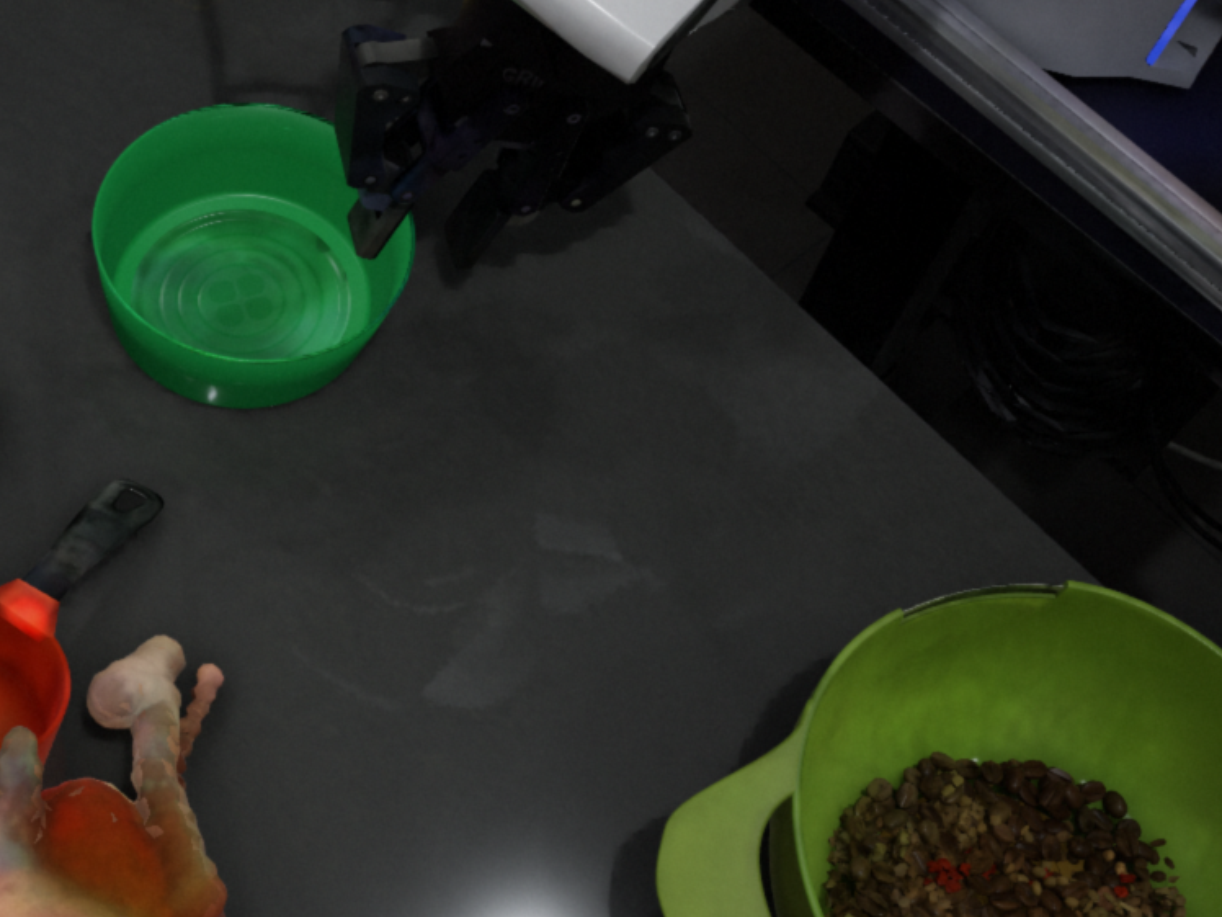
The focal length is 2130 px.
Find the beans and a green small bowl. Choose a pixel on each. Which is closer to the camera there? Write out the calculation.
Beans: at (948, 883), depth: about 71.6 cm
Green small bowl: at (221, 262), depth: about 83.2 cm
Compare the depths: 71.6 < 83.2
Closer to the camera: beans
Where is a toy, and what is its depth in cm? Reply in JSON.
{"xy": [75, 863], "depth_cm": 64.7}
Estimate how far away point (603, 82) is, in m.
0.705
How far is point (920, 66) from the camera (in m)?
1.063
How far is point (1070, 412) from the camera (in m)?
1.164
